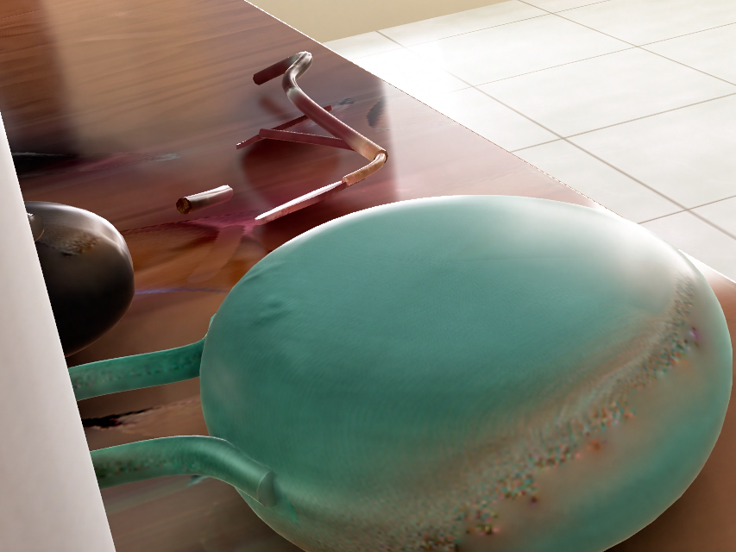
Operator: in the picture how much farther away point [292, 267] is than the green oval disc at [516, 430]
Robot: Roughly 0.045 metres
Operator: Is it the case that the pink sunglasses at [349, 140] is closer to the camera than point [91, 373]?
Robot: Nope
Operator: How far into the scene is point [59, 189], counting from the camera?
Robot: Roughly 0.400 metres
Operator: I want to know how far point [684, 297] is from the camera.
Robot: Roughly 0.200 metres
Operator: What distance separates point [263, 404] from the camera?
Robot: Roughly 0.193 metres
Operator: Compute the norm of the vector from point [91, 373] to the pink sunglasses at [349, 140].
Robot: Roughly 0.159 metres
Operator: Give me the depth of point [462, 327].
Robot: Roughly 0.195 metres
